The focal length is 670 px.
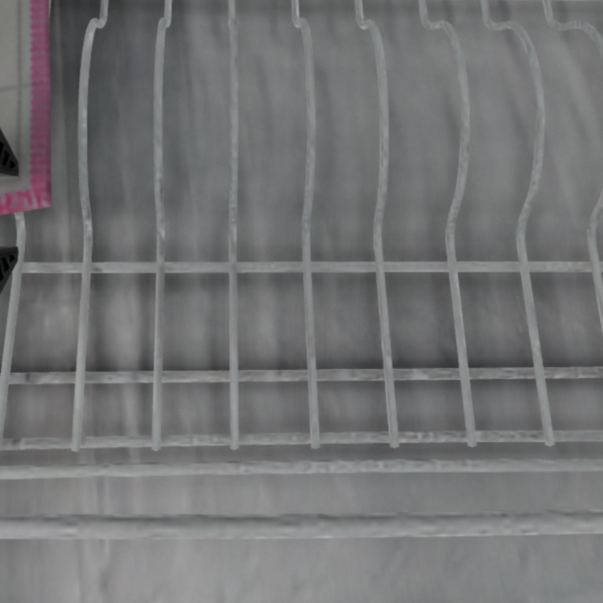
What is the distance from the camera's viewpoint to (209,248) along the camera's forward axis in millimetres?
274

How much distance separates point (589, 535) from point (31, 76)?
0.259 metres

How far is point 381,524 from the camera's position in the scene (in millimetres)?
164

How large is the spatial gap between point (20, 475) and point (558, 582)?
192 mm

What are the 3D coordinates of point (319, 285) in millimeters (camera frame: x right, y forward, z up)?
(7, 276, 7)

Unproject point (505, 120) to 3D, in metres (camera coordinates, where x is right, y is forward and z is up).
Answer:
(0.091, 0.303, 0.082)

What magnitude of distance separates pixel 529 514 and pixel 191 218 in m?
0.168

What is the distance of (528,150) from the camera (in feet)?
0.986

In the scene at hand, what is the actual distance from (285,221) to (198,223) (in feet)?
0.119

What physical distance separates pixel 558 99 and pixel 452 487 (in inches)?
7.01

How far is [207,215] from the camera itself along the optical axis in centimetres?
27.7

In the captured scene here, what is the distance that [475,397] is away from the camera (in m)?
0.274

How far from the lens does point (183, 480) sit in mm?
254

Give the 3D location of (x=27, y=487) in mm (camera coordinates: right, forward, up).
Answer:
(-101, 246, -68)

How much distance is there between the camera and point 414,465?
213 mm

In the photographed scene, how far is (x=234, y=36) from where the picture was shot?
234 mm

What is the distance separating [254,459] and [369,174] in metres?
0.127

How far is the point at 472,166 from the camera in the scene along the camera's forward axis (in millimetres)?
296
